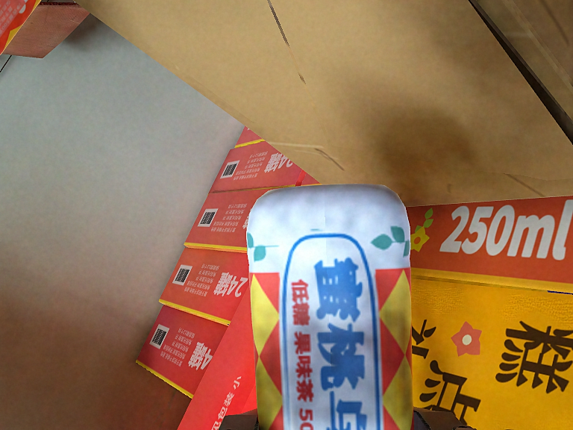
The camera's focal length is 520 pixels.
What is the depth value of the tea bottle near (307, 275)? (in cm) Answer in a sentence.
The distance between the lens and the tea bottle near (307, 275) is 17.2 cm.
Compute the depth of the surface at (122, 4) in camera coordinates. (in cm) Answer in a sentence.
The z-distance from the camera to the surface at (122, 4) is 36.0 cm.
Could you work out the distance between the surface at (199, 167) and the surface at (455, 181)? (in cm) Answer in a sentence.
The direct distance between the surface at (199, 167) and the surface at (455, 181) works out to 58.1 cm.
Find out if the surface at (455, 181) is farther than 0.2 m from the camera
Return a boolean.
True
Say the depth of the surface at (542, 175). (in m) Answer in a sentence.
The surface at (542, 175) lies at roughly 0.344 m from the camera.
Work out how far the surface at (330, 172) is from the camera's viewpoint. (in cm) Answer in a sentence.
The estimated depth of the surface at (330, 172) from the camera is 47.1 cm.
